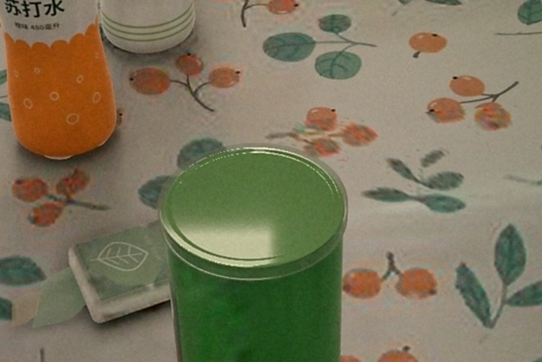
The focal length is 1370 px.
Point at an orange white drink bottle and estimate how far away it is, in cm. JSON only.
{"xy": [69, 39], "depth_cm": 78.0}
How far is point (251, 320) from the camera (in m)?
0.495
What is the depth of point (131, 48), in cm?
90.7
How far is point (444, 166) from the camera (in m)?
0.804
